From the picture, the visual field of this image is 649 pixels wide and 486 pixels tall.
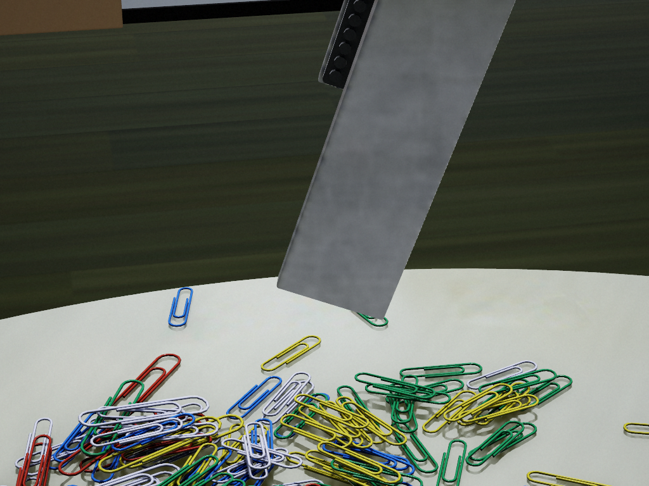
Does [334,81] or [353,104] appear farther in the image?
[334,81]

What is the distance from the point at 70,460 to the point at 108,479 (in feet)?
0.054

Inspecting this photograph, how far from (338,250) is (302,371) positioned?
0.275m

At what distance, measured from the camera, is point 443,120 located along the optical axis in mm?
254

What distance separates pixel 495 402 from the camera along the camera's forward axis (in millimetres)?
514

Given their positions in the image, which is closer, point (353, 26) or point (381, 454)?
point (353, 26)

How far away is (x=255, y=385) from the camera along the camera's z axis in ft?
1.757

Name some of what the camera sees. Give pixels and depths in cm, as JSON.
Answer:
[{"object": "yellow paper clip", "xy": [373, 462], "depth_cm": 48.2}, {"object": "white paper clip", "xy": [155, 417], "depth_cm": 49.8}]

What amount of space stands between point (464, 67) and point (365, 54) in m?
0.017

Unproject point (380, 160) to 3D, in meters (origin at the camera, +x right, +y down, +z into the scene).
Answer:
(0.010, -0.015, 0.259)

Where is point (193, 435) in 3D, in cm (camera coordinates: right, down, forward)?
(-4.5, 6.6, 49.1)

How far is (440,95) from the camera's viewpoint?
0.251 m

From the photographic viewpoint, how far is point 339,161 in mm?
260

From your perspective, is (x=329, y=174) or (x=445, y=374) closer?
(x=329, y=174)

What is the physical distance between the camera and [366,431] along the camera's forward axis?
0.507 m

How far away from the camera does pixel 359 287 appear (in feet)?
0.900

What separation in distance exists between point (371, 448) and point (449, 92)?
265mm

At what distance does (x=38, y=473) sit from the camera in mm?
477
